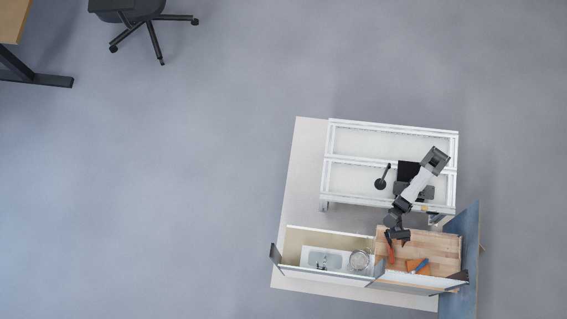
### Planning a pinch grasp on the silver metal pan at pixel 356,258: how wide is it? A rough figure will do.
0.1 m.

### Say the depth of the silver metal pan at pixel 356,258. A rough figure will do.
2.4 m.

